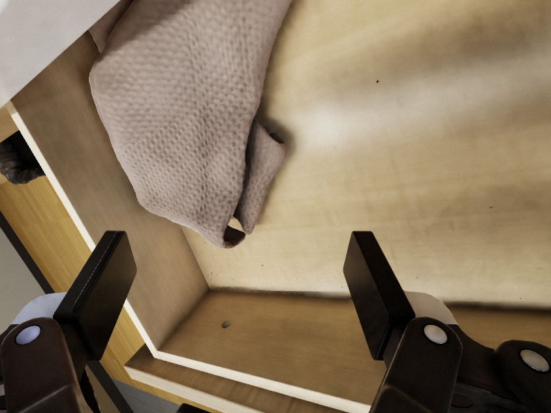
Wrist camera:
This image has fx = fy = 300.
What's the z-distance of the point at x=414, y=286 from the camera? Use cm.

The depth is 24.5 cm.

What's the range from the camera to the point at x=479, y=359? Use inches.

3.0 in.

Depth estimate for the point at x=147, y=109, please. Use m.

It's 0.213 m away.

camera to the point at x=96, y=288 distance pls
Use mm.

Estimated at 84 mm.

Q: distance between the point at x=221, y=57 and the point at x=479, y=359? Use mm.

Close to 193 mm.

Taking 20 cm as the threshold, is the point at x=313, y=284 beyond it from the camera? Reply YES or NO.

YES

